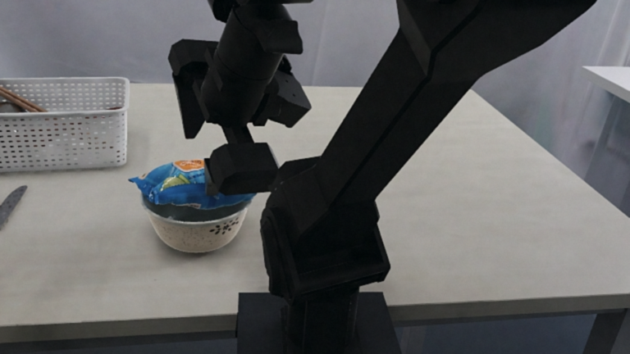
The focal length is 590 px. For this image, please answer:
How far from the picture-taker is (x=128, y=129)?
0.97 meters

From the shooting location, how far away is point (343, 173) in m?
0.38

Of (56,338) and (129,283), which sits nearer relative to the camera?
(56,338)

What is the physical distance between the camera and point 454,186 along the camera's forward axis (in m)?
0.87

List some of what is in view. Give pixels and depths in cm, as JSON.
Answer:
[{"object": "white basket", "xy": [70, 152], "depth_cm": 81.2}]

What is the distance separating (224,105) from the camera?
21.52 inches

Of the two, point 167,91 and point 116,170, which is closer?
point 116,170

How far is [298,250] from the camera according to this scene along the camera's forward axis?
0.44 m

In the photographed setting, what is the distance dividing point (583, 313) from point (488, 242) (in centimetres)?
14.5

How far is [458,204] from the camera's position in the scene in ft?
2.69

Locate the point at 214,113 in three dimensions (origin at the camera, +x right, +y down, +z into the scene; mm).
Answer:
(-94, -59, 553)

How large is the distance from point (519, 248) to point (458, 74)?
0.49m

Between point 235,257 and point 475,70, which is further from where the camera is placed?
point 235,257

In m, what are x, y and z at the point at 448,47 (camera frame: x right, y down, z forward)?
(0.059, -0.057, 0.260)

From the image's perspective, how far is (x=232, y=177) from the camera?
52.5 cm

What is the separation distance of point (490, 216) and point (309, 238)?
43.9cm

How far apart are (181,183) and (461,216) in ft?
1.23

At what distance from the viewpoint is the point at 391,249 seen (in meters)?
0.71
